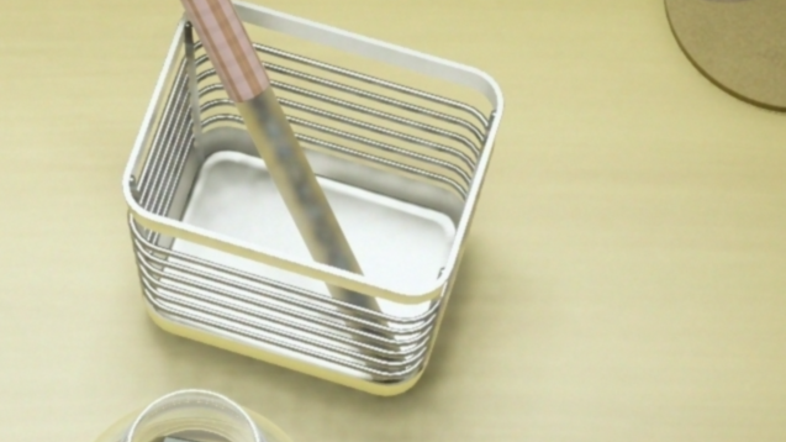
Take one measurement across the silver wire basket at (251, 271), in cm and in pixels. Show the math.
Actual span: about 10.9 cm
Edge pixels: (134, 143), (466, 243)
Span in pixels = sqrt((466 - 134)^2 + (243 - 143)^2) = 347 px
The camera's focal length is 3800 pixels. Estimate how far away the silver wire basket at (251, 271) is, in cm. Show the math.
Depth = focal length * actual span / span in pixels = 3800 * 10.9 / 347 = 119.4 cm
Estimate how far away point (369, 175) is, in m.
1.275
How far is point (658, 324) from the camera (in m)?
1.267
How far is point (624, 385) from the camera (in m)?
1.258
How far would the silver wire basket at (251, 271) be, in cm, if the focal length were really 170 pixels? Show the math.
Depth = focal length * actual span / span in pixels = 170 * 10.9 / 347 = 5.3 cm
